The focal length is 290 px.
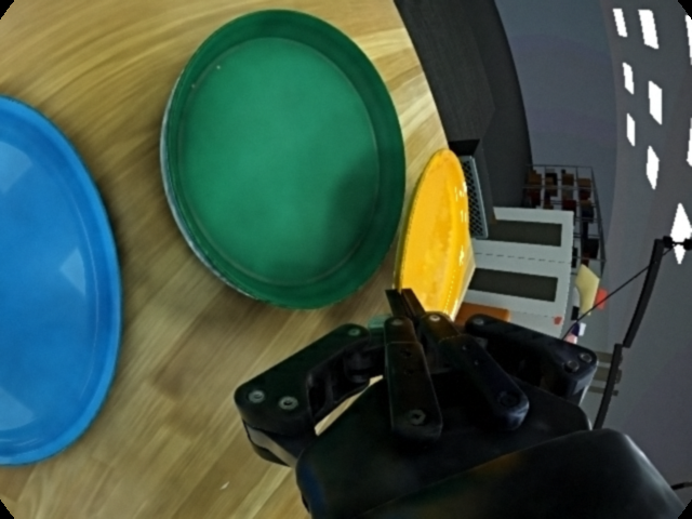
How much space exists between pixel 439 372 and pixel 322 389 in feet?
0.133

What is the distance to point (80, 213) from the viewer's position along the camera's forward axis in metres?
0.092

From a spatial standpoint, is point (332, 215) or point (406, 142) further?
point (406, 142)

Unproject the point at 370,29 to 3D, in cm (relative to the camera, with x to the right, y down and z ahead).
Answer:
(2.5, -23.4, 23.0)

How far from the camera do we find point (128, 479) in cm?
10.6

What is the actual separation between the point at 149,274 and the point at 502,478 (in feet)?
0.516

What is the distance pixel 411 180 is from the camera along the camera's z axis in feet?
1.001

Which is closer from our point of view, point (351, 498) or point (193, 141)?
point (351, 498)

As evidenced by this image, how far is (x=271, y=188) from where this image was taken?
158mm

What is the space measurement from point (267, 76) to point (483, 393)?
0.183 metres

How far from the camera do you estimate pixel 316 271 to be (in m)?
0.192

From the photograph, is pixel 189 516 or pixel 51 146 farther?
pixel 189 516

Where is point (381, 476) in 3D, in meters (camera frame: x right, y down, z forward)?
(0.008, 0.047, 0.050)

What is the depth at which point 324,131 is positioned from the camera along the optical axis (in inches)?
7.24

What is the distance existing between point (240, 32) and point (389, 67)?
0.195 m

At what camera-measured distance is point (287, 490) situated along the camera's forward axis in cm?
20.7

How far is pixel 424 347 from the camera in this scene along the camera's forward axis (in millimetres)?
116

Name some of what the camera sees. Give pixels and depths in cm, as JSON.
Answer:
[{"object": "green plate", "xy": [309, 157], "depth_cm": 17.7}, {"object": "yellow plate", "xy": [421, 258], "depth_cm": 19.7}]
